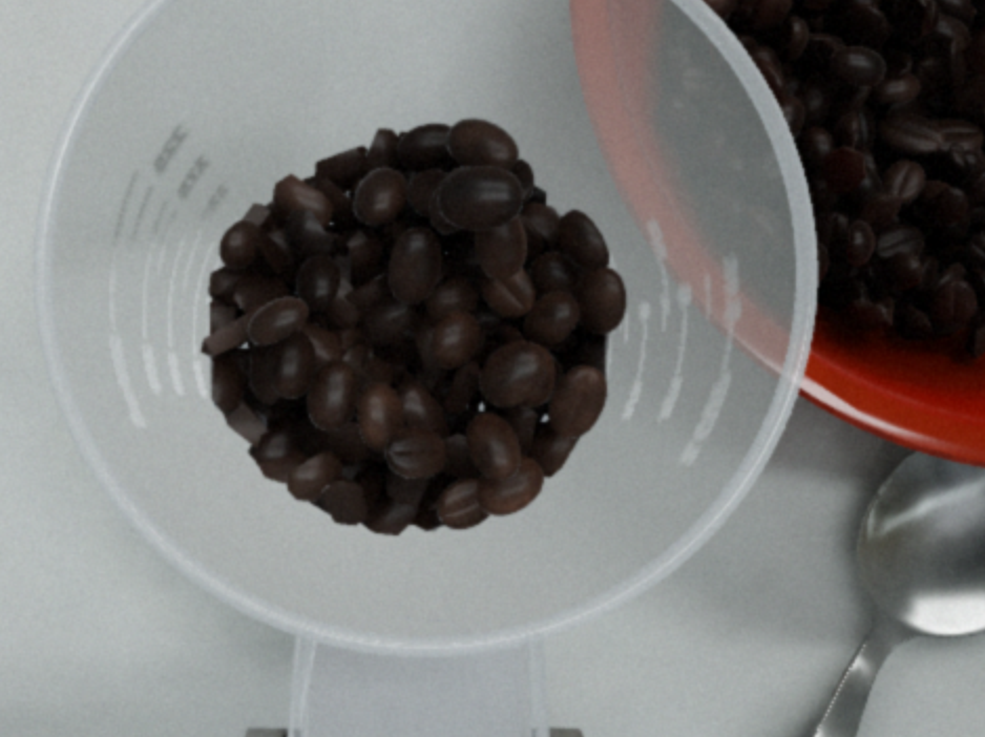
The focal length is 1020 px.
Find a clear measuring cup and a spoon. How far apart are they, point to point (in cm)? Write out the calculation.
Clear measuring cup: at (418, 305), depth ~ 17.3 cm
Spoon: at (914, 576), depth ~ 21.8 cm
Offset across the image ~ 12.1 cm
Depth offset = 21.8 - 17.3 = 4.5 cm
Straight-line distance = sqrt(offset across the image**2 + depth offset**2) = sqrt(12.1**2 + 4.5**2) = 12.9 cm
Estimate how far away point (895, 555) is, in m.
0.218
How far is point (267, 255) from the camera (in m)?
0.169
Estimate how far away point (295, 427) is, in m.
0.175
